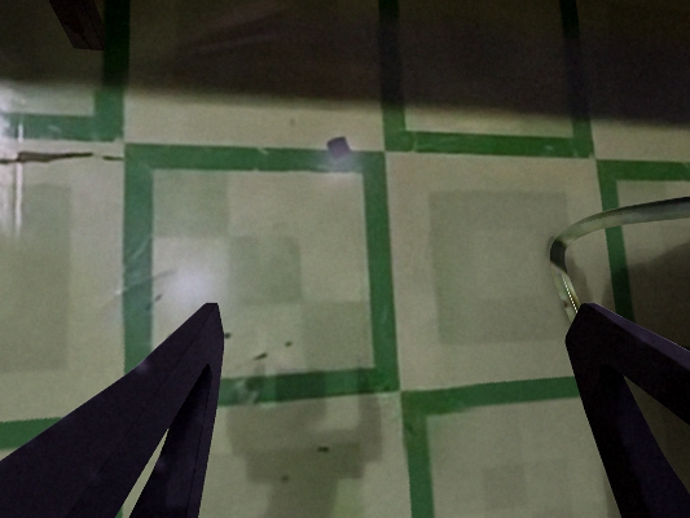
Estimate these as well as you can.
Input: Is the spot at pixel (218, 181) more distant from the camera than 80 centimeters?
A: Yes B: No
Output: B
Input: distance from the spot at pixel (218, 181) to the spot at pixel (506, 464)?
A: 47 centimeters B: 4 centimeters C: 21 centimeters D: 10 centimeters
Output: A
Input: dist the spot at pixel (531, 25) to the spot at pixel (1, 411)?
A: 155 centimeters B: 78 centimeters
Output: B
